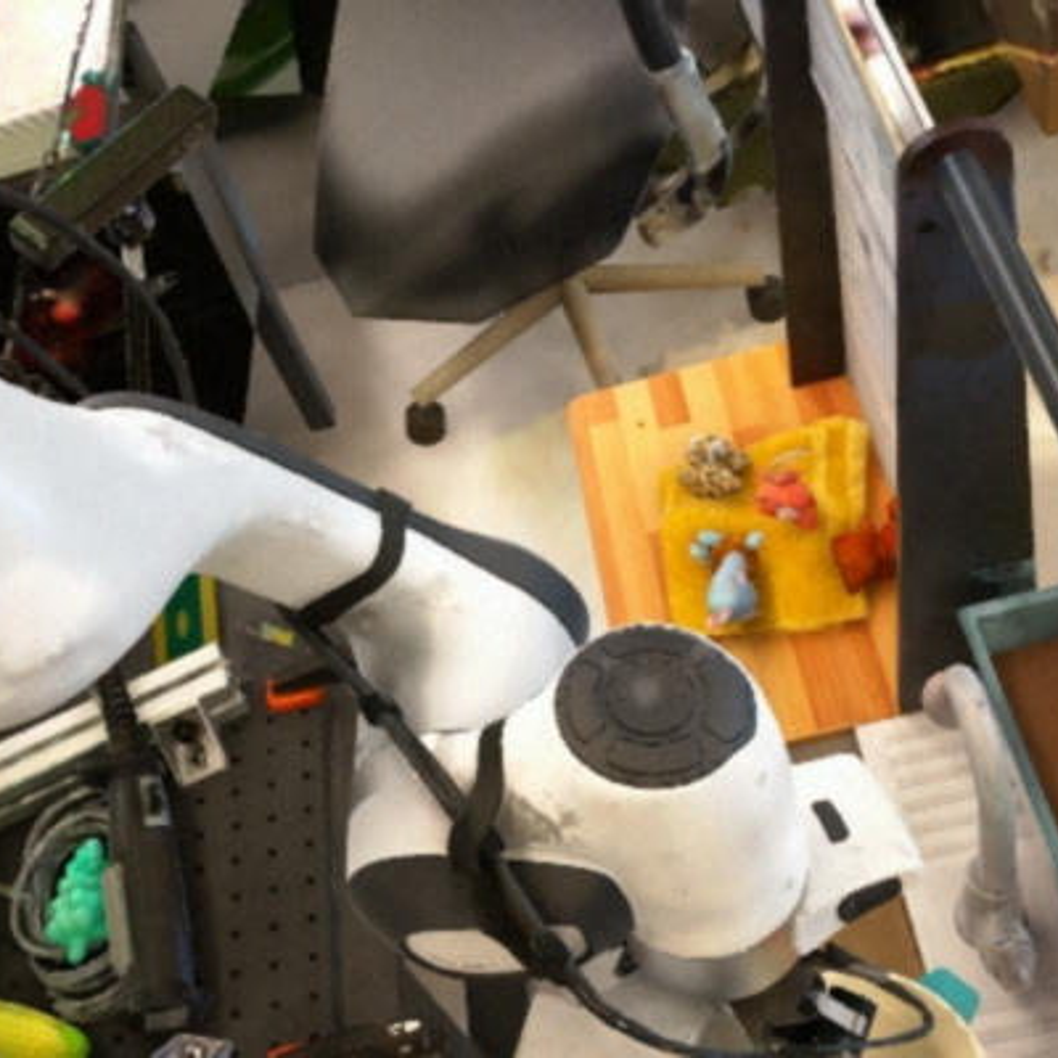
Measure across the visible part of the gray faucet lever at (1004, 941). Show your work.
Real span ≈ 4.9 cm
Opposite edges: (1002, 910), (1009, 991)
Span in pixels = √((1009 − 1002)² + (991 − 910)²) = 81 px
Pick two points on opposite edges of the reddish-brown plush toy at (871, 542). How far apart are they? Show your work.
Real span ≈ 5.3 cm
Opposite edges: (861, 518), (887, 581)
Span in pixels = √((887 − 861)² + (581 − 518)²) = 68 px
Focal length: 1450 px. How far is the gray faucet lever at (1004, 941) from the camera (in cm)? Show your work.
Depth = focal length × real span ÷ span in pixels = 1450 × 4.9 ÷ 81 = 87.7 cm
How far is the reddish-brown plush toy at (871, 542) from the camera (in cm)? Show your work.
Depth = focal length × real span ÷ span in pixels = 1450 × 5.3 ÷ 68 = 113.0 cm
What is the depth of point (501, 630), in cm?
59.1
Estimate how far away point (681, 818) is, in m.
0.502
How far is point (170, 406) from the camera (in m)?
0.516
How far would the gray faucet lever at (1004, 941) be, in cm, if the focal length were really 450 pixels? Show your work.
Depth = focal length × real span ÷ span in pixels = 450 × 4.9 ÷ 81 = 27.2 cm
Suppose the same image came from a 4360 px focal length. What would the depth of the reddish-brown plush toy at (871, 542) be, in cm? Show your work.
Depth = focal length × real span ÷ span in pixels = 4360 × 5.3 ÷ 68 = 339.8 cm
